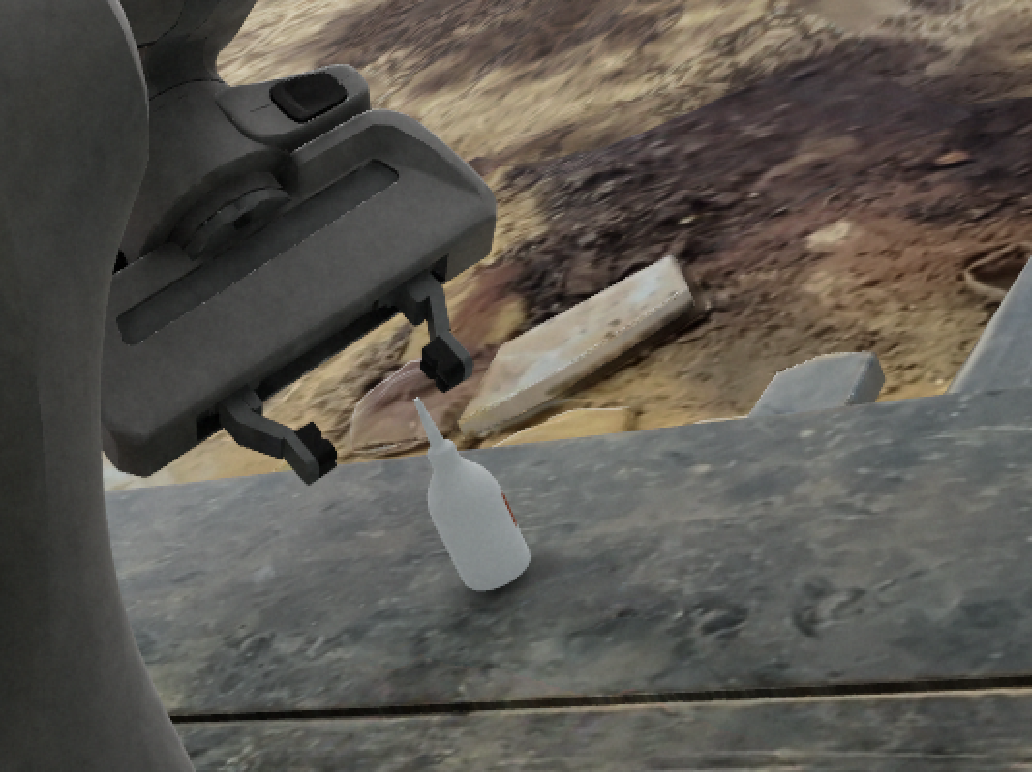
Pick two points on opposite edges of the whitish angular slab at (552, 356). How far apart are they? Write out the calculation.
True span ≈ 14.7 cm
Opposite edges: (468, 402), (687, 285)
Apparent span = √((687 - 468)² + (402 - 285)²) = 248 px
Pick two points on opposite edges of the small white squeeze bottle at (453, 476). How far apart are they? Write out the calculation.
True span ≈ 8.6 cm
Opposite edges: (414, 398), (507, 584)
Apparent span = √((507 - 414)² + (584 - 398)²) = 208 px
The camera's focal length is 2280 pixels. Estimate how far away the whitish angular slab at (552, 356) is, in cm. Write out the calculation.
Depth = focal length × true span / apparent span = 2280 × 14.7 / 248 = 135.1 cm
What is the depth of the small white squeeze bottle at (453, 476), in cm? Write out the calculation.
Depth = focal length × true span / apparent span = 2280 × 8.6 / 208 = 94.3 cm
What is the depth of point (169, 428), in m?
0.924
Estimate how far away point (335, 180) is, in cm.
98.5
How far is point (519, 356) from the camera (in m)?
1.366
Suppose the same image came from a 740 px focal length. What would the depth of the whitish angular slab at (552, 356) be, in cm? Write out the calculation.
Depth = focal length × true span / apparent span = 740 × 14.7 / 248 = 43.9 cm
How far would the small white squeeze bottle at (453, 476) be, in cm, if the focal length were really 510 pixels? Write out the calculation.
Depth = focal length × true span / apparent span = 510 × 8.6 / 208 = 21.1 cm
